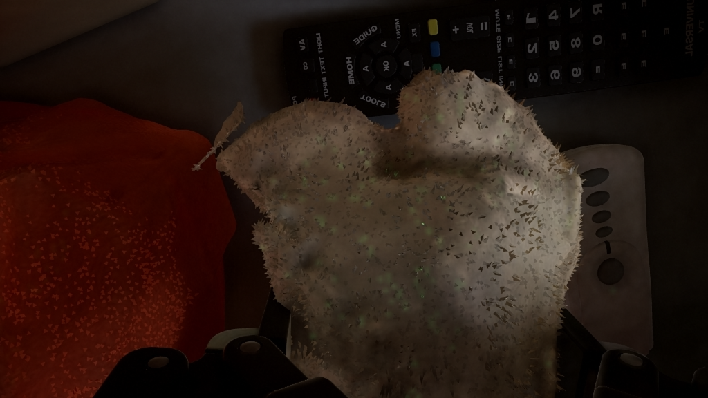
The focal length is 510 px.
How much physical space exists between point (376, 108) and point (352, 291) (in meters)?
0.155

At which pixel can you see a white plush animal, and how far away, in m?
(418, 282), 0.115 m

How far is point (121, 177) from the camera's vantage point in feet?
0.592

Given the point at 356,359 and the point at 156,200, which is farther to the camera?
the point at 156,200

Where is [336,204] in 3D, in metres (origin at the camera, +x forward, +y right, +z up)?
(0.133, -0.005, -0.001)

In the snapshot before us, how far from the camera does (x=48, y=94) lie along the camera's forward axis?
272 mm

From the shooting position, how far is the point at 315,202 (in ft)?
0.446

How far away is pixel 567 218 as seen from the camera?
0.465 ft

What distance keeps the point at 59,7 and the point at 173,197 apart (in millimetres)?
97

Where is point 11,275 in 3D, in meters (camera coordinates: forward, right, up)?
(0.136, -0.091, -0.020)

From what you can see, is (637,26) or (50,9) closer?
(50,9)

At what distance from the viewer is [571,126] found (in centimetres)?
28.5

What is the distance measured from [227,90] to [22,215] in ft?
0.479

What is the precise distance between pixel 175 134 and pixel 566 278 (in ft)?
0.611

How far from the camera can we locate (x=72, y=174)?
0.532 ft

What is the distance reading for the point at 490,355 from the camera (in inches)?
4.69

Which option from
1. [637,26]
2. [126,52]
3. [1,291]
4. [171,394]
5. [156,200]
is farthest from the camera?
[126,52]

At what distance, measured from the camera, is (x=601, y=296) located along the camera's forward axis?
27.3cm
